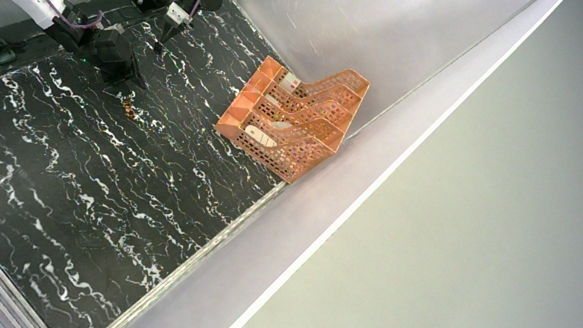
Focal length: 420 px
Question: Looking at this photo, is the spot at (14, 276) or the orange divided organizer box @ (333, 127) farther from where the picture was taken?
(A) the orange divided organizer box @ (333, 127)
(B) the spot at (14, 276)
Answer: A

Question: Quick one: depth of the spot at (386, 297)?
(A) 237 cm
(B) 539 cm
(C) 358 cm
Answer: A

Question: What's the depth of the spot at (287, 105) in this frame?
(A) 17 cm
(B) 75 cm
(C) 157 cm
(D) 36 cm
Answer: C

